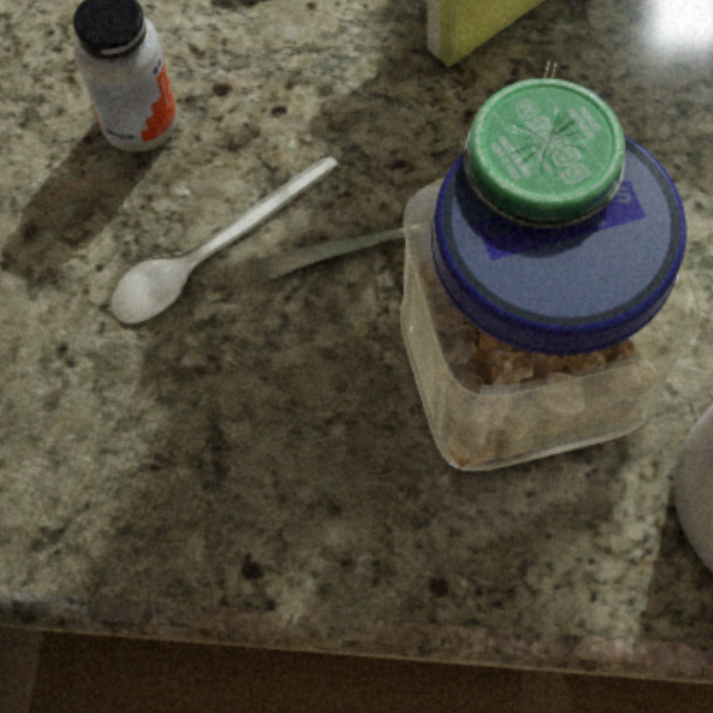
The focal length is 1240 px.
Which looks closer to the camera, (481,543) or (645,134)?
(481,543)

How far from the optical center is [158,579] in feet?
2.215

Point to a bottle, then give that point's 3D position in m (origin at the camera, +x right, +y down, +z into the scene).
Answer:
(127, 119), at (-0.139, -0.145, 0.747)

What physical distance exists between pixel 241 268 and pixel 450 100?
0.179 meters

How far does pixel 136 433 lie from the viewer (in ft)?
2.325

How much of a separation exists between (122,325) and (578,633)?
0.314 meters

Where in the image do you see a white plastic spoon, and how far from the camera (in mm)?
(145, 301), 728 mm

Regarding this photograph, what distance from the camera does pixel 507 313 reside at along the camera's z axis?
0.543 m

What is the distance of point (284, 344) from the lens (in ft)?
2.392

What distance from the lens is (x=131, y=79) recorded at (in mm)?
714

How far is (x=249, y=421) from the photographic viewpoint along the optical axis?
0.710 metres

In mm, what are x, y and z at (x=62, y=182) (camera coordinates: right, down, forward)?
(-186, -110, 776)

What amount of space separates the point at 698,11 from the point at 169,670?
545mm

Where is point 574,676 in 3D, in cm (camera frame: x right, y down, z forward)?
(13.0, 19.0, 74.3)

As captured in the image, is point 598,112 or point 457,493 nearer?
point 598,112

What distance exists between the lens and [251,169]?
777mm

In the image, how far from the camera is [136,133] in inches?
29.98

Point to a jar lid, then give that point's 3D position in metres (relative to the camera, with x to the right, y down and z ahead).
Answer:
[519,158], at (0.074, -0.089, 0.556)

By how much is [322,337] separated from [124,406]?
4.80 inches

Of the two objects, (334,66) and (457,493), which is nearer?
(457,493)
